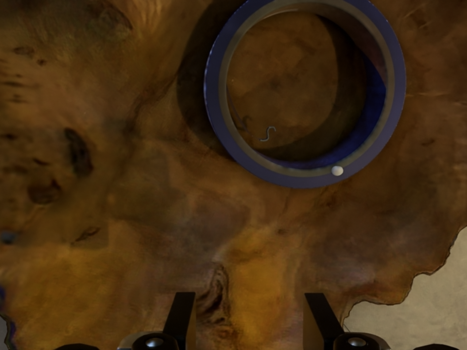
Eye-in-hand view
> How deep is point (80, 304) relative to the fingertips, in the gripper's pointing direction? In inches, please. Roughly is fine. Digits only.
2
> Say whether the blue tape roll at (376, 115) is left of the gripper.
Nope.
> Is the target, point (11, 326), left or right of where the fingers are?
left
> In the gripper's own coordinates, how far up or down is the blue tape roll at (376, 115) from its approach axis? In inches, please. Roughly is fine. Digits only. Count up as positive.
3
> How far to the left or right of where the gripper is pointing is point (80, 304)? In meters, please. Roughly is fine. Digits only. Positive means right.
-0.08
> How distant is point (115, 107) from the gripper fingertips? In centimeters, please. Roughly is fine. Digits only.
12
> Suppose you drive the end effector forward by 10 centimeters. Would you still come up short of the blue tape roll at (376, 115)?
Nope.
